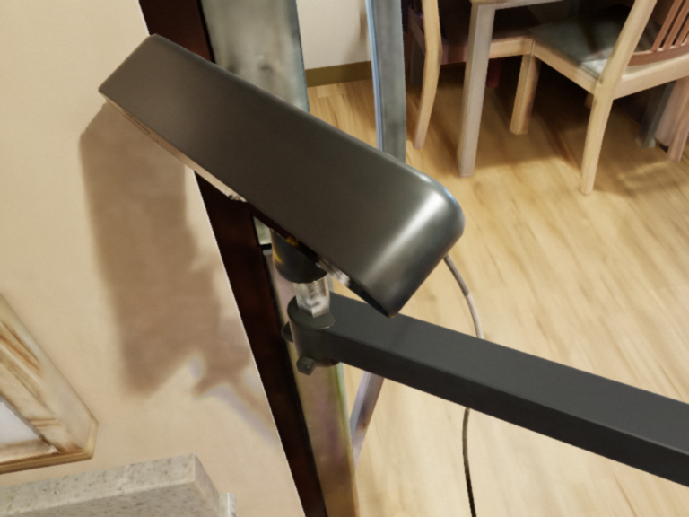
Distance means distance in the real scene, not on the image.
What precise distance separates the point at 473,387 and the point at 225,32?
0.725ft

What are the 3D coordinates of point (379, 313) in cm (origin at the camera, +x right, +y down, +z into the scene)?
(1.7, 2.6, 26.6)

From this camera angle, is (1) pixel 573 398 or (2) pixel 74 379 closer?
(1) pixel 573 398

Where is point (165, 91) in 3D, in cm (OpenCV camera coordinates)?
(-6.9, -6.5, 21.6)

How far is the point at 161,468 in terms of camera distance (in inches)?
20.93

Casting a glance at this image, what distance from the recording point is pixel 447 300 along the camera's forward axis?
1.860 m

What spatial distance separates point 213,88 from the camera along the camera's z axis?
20.5 centimetres

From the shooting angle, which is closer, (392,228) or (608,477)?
(392,228)

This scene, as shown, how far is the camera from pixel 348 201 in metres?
0.156

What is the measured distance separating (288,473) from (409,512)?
36.19 inches

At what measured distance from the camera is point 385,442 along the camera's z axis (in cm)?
153.0

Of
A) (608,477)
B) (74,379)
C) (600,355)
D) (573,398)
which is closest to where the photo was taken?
(573,398)

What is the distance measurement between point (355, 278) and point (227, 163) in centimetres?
6.7

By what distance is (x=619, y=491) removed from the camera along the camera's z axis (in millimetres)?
1404

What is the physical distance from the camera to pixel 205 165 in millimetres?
187

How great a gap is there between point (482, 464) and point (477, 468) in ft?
0.059

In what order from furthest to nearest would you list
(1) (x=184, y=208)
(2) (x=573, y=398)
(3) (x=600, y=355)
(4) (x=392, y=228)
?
(3) (x=600, y=355) → (1) (x=184, y=208) → (2) (x=573, y=398) → (4) (x=392, y=228)

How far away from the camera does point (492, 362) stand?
0.796ft

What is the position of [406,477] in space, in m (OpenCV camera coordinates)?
(0.164, 0.573, 1.462)

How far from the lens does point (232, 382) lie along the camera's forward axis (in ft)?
1.526

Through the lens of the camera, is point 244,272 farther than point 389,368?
Yes

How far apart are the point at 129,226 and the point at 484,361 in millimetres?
218

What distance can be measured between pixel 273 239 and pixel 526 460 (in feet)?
4.741
